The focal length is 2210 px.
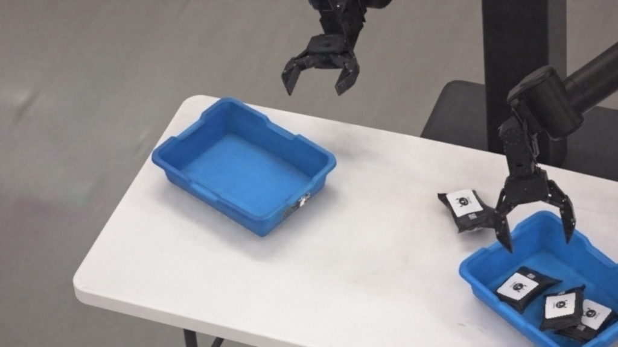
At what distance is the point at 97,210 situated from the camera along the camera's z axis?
18.246 feet

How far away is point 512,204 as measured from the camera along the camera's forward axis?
161.99 inches

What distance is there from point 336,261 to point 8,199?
1529mm

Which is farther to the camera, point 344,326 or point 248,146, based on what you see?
point 248,146

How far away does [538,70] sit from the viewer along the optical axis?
13.335 feet

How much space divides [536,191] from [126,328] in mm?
1486

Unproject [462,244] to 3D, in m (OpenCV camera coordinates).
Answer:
(0.301, 0.140, 4.336)

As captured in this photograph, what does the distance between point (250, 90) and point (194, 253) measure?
152.5cm

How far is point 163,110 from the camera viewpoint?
5813 millimetres

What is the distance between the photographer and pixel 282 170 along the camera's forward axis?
4.52 meters

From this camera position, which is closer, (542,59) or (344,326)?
(344,326)

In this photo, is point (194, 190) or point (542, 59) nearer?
point (194, 190)

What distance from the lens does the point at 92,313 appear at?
530.9 cm

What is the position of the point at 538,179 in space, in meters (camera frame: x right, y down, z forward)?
(0.425, 0.012, 4.092)

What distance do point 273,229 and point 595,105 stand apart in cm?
72.2

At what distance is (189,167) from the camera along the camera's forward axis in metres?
4.54

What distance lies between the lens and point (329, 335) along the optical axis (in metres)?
4.19
